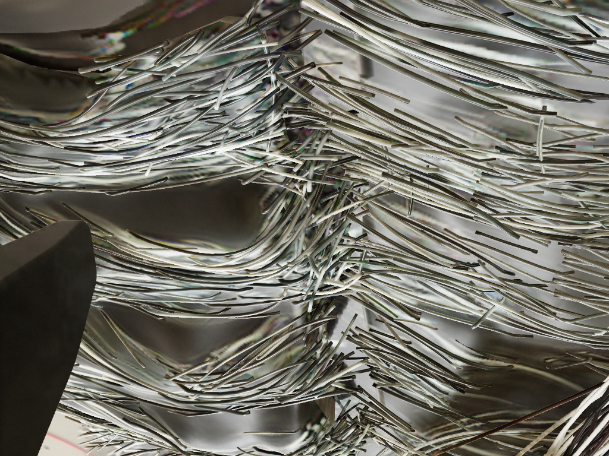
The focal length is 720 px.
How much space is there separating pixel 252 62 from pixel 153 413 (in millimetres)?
263

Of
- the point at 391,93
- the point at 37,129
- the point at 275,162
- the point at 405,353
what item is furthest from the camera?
the point at 405,353

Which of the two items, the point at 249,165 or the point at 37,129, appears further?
the point at 37,129

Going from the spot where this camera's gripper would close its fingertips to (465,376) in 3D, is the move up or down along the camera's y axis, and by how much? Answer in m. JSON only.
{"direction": "down", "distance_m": 0.070}

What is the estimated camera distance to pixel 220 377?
37.0cm

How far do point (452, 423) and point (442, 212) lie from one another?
138 mm

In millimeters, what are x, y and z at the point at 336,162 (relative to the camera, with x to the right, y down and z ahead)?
(14, -28, 313)

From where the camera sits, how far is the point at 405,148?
0.294 metres

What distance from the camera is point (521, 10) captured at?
24.9cm

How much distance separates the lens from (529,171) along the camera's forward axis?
0.280m

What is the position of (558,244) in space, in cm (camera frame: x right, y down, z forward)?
(10.5, 0.7, 29.8)

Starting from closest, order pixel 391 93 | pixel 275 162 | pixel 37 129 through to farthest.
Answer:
pixel 391 93
pixel 275 162
pixel 37 129

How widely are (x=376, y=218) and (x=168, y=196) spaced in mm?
99

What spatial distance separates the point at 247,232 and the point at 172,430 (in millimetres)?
187

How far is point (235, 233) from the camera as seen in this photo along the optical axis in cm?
31.8

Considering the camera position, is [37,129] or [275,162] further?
[37,129]

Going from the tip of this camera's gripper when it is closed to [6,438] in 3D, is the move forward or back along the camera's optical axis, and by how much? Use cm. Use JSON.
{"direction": "back", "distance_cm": 2.6}

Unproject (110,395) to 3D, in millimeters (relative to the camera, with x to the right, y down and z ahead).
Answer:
(-123, 107, 461)

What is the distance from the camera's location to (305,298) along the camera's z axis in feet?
1.116

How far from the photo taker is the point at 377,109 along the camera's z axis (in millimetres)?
285

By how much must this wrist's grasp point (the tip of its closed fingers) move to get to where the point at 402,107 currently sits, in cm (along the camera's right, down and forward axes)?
(2.8, -5.2, 17.6)

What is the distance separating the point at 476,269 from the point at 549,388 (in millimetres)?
79

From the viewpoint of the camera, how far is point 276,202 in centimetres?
31.2

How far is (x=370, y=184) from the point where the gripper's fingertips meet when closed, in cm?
21.5

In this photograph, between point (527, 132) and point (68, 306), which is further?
point (527, 132)

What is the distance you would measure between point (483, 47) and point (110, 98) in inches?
6.29

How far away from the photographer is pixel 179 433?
1.447 ft
